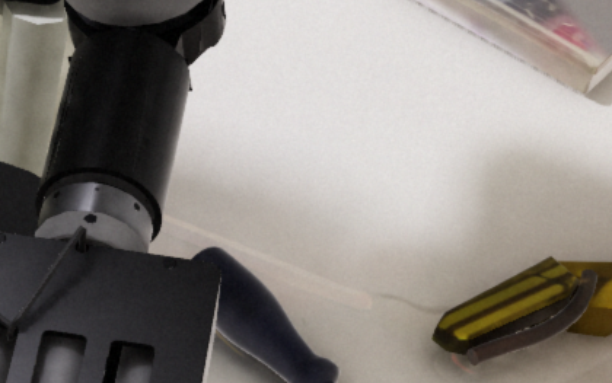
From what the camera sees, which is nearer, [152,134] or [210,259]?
[152,134]

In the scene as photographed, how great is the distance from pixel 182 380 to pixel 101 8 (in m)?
0.196

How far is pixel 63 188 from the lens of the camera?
1012 millimetres

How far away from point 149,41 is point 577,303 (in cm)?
33.4

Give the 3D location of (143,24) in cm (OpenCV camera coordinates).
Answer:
(-6.8, -7.0, 107.8)

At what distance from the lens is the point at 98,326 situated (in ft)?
3.163

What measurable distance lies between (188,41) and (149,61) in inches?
1.54

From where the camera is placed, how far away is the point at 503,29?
4.912 feet

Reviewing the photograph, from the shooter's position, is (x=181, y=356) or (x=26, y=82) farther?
(x=26, y=82)

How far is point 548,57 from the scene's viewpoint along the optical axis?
1489mm

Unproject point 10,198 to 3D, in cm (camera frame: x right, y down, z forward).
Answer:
(-20.9, 0.5, 183.1)

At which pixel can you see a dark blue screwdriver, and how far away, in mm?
(268, 337), 1232 mm

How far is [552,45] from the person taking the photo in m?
1.482

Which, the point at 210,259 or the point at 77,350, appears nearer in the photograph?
the point at 77,350

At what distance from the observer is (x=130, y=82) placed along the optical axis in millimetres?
1047

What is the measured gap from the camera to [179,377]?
951mm

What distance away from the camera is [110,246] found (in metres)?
0.992

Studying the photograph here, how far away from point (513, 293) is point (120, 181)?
0.336 m
